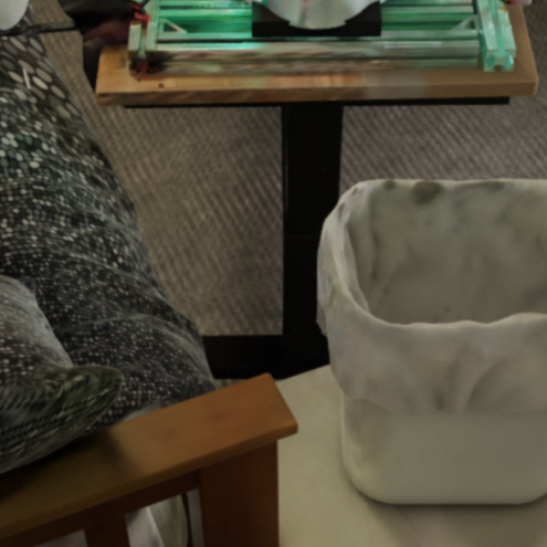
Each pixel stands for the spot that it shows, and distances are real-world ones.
dist pixel (336, 259) to pixel (6, 213):
550 millimeters
camera range to pixel (70, 418):
973 millimeters
closest to lens, pixel (3, 453) or pixel (139, 192):
Pixel (3, 453)
pixel (411, 21) depth estimate:
1747 millimeters
front-most of pixel (6, 213), pixel (336, 259):
Pixel (336, 259)
pixel (117, 375) z distance from camera:
983 millimeters
